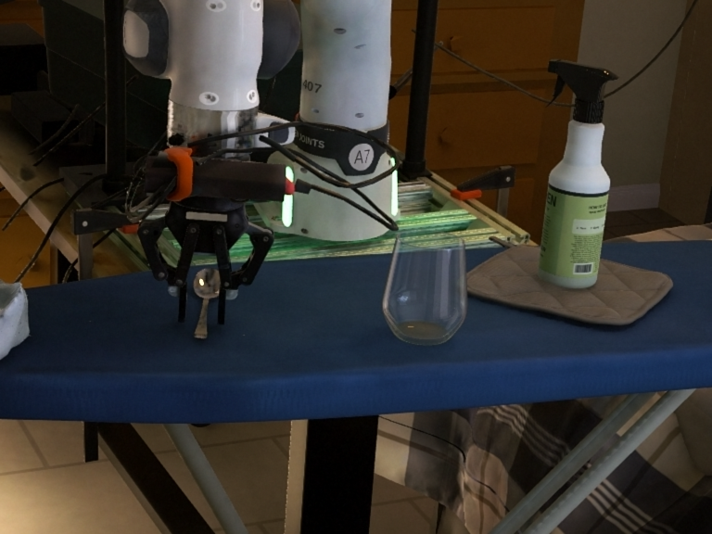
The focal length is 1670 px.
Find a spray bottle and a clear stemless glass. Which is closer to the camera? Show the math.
Spray bottle: pixel (579, 244), depth: about 186.0 cm
Clear stemless glass: pixel (423, 258), depth: about 166.2 cm
Compare the depths: 166.2 < 186.0
Closer to the camera: clear stemless glass
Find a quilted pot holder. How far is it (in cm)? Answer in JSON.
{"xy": [621, 291], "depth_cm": 188.1}
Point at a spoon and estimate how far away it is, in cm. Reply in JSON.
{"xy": [209, 288], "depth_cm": 179.8}
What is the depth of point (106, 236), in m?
2.128
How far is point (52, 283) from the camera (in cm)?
316.9
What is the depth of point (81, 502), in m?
3.106
